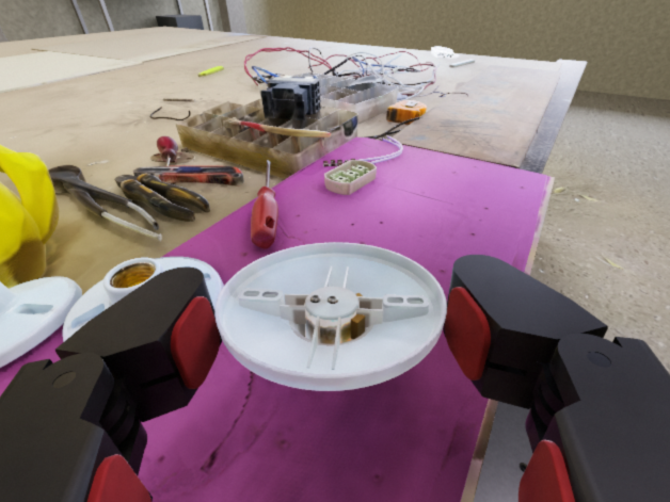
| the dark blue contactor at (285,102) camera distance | 0.528 m |
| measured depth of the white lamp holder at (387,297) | 0.172 m |
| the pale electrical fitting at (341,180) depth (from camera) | 0.409 m |
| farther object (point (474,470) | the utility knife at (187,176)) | the utility knife at (187,176) |
